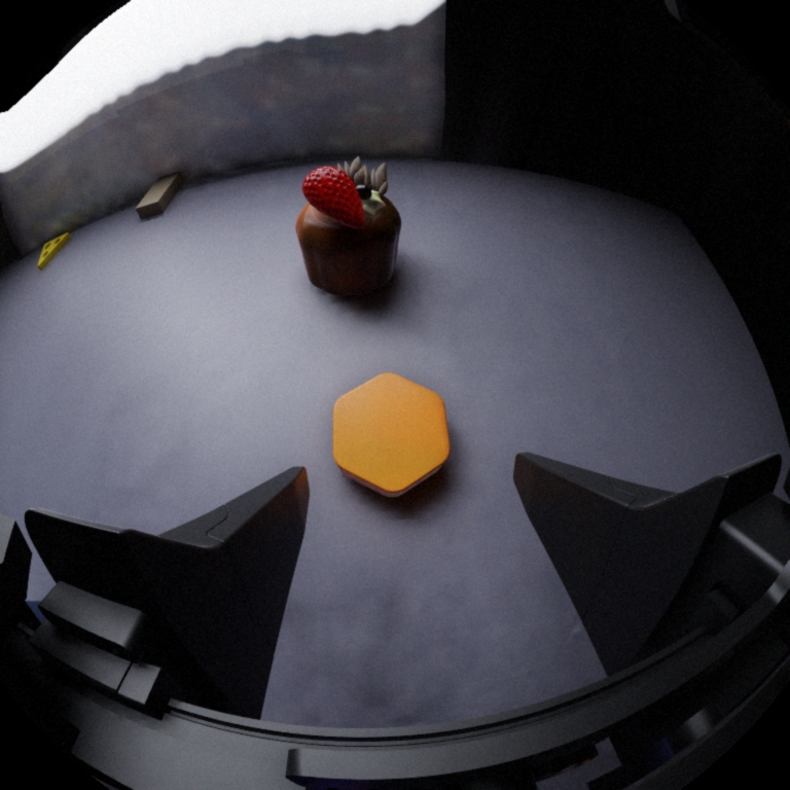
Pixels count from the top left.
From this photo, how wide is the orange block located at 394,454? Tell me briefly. Side to side, the width of the orange block located at 394,454 is about 2.0 inches.
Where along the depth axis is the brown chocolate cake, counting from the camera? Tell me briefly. Along the camera's viewing axis, the brown chocolate cake is 5.3 inches out.
